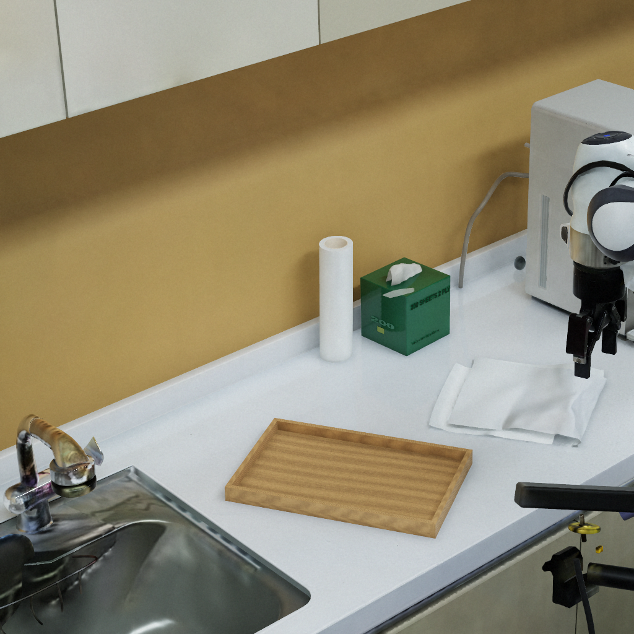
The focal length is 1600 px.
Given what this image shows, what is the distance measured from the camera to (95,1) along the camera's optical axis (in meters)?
1.95

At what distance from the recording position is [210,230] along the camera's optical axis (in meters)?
2.61

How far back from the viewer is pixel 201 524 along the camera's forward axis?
240.3 cm

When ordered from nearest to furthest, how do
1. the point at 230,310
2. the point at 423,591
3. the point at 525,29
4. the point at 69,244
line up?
the point at 423,591 < the point at 69,244 < the point at 230,310 < the point at 525,29

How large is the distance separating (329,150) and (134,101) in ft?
1.39

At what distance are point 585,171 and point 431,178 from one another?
77.8 centimetres

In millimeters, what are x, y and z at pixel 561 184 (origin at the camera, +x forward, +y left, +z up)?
(2818, -431, 232)

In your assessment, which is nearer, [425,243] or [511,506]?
[511,506]

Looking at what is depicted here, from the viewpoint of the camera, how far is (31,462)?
2346 millimetres

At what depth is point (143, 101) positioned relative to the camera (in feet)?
7.99

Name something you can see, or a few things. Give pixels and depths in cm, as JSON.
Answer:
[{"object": "wooden tray wall", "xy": [386, 520], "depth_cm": 234.1}, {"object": "faucet", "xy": [29, 509], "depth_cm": 237.1}, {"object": "white paper roll", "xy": [342, 299], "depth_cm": 274.4}, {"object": "hose", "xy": [495, 186], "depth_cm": 296.2}, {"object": "white paper towel", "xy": [554, 404], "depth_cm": 262.3}, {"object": "green tissue box", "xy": [403, 309], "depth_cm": 277.0}]

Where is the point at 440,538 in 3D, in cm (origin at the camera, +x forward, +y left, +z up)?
(232.6, -17.9, -32.1)

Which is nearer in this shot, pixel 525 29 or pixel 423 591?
pixel 423 591

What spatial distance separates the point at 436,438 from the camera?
256.9 centimetres

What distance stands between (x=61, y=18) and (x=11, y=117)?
0.13 m

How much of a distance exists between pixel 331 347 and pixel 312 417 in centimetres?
18.9

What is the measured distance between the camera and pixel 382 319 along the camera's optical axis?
2822 mm

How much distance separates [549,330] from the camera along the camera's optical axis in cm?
287.9
